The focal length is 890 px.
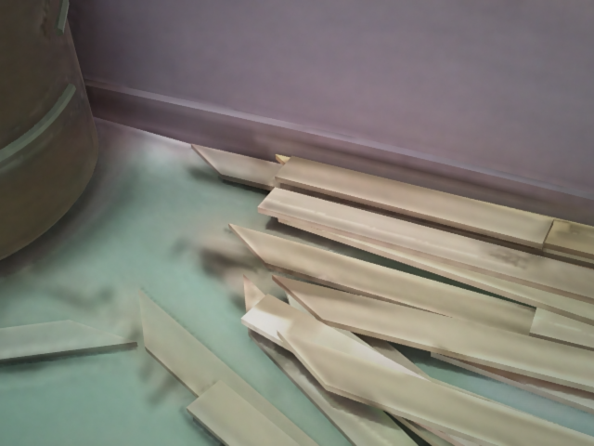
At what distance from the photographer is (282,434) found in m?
0.189

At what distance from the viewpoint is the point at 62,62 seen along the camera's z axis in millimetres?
234

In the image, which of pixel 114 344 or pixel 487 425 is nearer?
pixel 487 425

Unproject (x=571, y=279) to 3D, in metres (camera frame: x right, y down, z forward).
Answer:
(0.065, 0.013, 0.210)

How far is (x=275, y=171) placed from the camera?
256mm

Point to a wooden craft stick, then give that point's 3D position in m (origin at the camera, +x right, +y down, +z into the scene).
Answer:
(223, 413), at (-0.016, 0.041, 0.194)

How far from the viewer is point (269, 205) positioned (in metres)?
0.239

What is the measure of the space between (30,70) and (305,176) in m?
0.077

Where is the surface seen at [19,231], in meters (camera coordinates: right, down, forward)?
(-0.073, 0.002, 0.236)

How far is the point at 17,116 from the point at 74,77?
0.029 meters

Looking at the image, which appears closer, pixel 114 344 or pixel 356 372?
pixel 356 372

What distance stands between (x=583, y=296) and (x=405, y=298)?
4.2 centimetres

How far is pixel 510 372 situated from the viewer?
199mm

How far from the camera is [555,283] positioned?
0.686 feet

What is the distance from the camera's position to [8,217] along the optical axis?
231mm

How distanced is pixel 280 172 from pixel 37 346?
0.080 meters

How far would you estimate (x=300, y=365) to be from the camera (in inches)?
8.08

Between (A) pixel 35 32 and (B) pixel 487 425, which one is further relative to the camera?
(A) pixel 35 32
